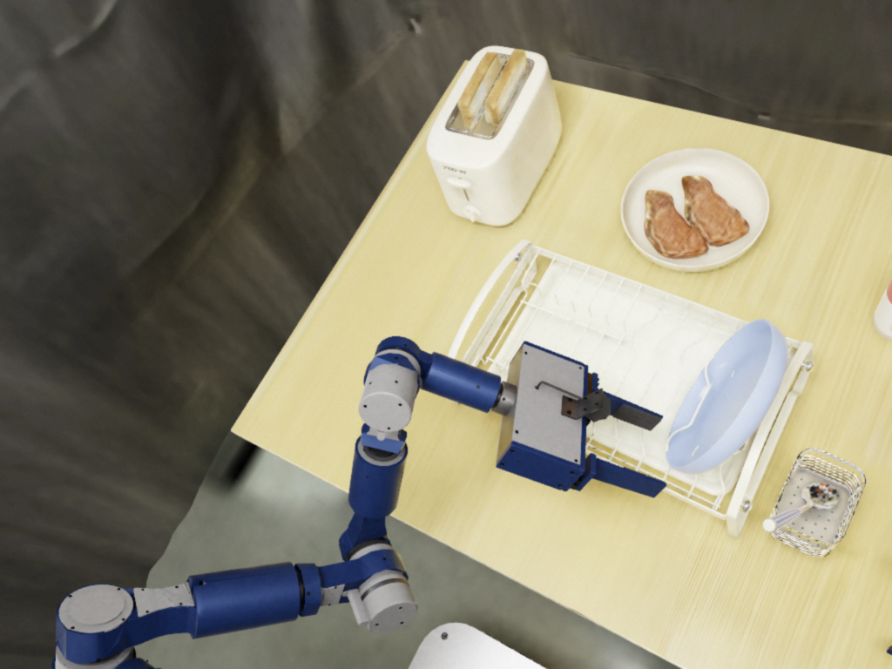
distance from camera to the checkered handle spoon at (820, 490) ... 97.7cm
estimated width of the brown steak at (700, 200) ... 6.5cm
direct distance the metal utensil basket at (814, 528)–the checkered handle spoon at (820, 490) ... 4.7cm
